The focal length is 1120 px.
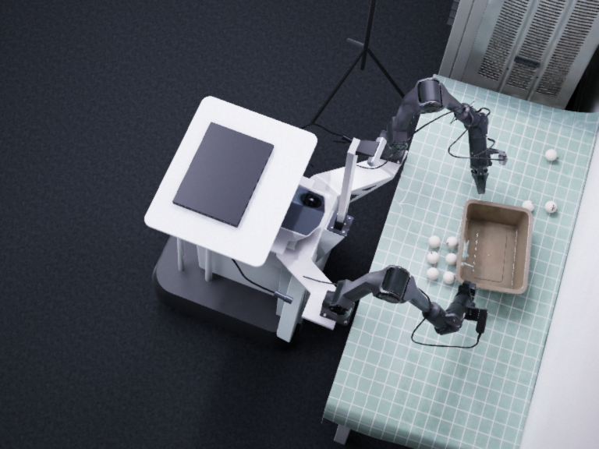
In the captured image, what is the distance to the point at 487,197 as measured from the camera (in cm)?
378.6

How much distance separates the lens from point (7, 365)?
4.239 meters

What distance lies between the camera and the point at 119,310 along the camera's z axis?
434.1cm

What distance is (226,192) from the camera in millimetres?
3646

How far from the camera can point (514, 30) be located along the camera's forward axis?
3.794 metres

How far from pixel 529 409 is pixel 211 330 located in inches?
53.44

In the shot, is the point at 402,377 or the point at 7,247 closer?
the point at 402,377

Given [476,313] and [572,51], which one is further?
[572,51]

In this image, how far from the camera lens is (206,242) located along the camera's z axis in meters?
3.595

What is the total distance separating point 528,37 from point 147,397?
1.912m

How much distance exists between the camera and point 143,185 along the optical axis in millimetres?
4557

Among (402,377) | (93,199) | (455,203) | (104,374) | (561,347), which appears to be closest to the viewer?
(561,347)

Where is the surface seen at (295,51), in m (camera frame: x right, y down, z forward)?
(-0.019, -0.748, 4.835)

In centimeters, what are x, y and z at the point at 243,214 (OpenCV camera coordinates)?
(-18.2, -3.2, 363.9)

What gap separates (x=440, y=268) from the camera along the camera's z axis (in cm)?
367.9

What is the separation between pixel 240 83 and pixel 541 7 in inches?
60.56

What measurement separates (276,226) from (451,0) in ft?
6.036

